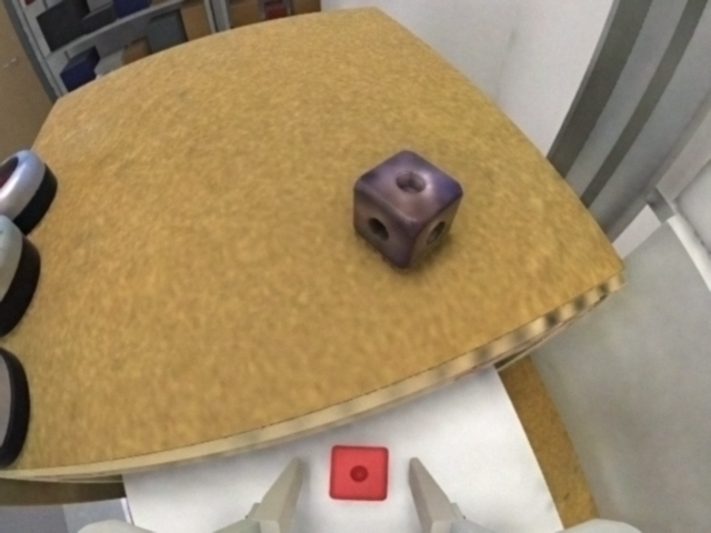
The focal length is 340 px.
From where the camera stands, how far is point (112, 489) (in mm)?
197

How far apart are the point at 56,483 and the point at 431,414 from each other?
280 millimetres

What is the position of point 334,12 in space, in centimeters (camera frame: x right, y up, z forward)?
(-2.4, 29.9, 32.3)

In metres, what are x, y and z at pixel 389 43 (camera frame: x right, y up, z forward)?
(0.032, 0.209, 0.272)

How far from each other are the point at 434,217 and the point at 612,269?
117mm

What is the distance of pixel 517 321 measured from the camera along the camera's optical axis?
0.452 ft

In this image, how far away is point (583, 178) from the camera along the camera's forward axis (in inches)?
7.79

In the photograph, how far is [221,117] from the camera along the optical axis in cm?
21.1

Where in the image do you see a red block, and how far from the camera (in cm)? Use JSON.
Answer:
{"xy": [369, 473], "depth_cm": 16.9}

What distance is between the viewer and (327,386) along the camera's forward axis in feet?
0.409

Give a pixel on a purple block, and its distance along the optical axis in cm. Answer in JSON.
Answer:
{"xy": [408, 205], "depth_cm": 12.4}

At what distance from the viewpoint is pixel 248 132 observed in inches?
7.90

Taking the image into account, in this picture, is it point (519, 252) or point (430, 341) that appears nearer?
point (430, 341)

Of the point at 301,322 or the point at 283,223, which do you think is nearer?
the point at 301,322

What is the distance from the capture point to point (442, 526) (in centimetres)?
11.0

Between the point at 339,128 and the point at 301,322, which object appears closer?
the point at 301,322

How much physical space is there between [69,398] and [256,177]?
0.507 ft

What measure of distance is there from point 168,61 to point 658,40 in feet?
1.342

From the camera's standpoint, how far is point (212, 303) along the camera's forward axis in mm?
142
